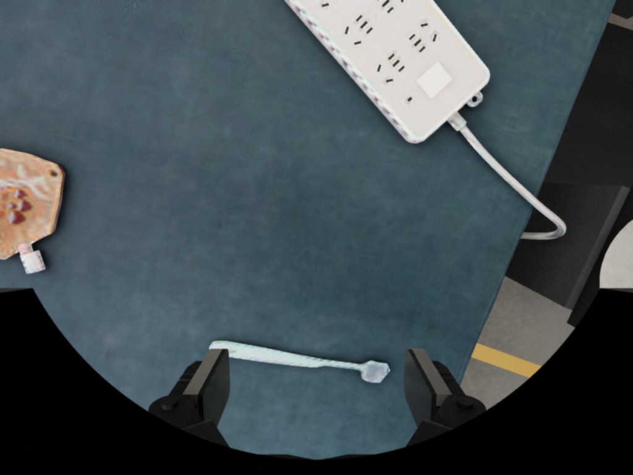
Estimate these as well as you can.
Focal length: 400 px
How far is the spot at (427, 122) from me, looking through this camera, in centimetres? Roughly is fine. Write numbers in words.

Thirty-seven centimetres.

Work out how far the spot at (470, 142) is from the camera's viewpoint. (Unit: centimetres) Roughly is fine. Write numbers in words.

Thirty-nine centimetres.

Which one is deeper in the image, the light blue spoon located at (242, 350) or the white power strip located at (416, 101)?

The light blue spoon.

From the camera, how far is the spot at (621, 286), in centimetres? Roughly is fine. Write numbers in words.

Thirty-eight centimetres.

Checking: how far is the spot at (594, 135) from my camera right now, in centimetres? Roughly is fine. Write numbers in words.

Ninety-five centimetres.

